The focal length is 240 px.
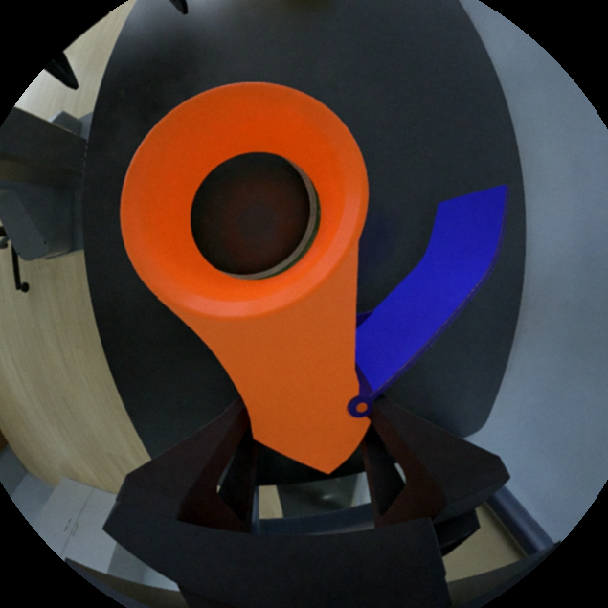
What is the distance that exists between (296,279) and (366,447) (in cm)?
7.3

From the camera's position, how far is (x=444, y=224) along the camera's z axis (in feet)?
0.365

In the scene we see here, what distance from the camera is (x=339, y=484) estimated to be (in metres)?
0.642

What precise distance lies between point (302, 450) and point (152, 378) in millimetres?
137

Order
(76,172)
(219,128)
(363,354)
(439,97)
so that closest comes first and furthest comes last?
(219,128) < (363,354) < (439,97) < (76,172)

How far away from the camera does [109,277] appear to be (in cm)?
13.3

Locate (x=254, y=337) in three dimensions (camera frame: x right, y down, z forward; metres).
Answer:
(-0.015, 0.010, 0.072)

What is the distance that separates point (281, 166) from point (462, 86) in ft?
0.658

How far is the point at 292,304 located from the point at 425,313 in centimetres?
5.5

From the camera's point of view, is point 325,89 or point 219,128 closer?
point 219,128

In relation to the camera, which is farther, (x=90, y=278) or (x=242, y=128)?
(x=90, y=278)

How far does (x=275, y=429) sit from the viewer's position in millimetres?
79

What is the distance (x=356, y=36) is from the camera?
0.106 metres

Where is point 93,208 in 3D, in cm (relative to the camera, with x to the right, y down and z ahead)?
(-15.2, -6.9, 11.8)

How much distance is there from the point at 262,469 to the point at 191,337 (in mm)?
146

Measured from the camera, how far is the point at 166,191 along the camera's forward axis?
0.255 ft

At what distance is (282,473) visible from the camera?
19.5 cm

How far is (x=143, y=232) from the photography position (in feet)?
0.219

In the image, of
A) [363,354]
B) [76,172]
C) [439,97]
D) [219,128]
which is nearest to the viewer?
[219,128]

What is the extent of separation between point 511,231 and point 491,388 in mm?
174

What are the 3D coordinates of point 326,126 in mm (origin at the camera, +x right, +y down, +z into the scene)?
(7, -56, 62)

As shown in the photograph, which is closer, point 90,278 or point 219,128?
point 219,128

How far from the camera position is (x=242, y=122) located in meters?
0.072
